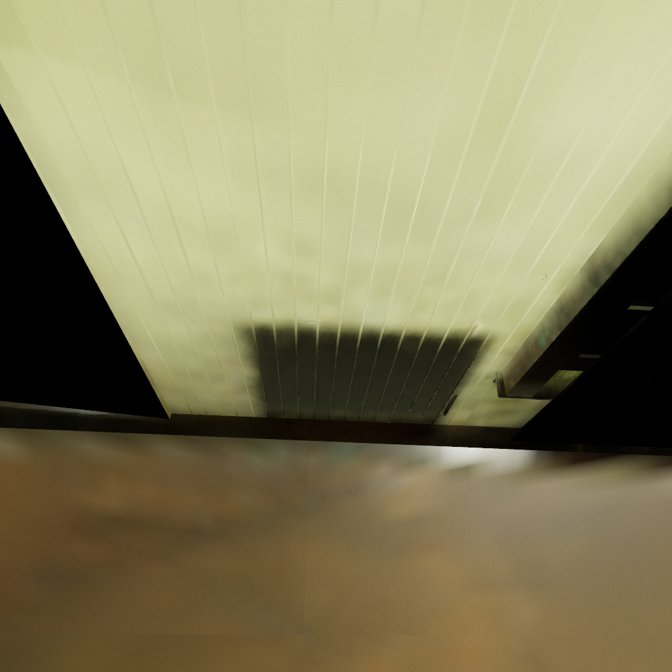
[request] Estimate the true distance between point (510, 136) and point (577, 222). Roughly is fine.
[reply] 0.4 meters
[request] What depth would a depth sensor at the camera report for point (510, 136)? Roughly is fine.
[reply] 1.2 meters
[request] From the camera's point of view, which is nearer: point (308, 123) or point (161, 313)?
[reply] Point (308, 123)
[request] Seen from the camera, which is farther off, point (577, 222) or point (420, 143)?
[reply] Point (577, 222)
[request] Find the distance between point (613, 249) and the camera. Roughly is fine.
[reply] 1.5 meters
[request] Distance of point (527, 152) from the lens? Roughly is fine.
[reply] 1.2 meters
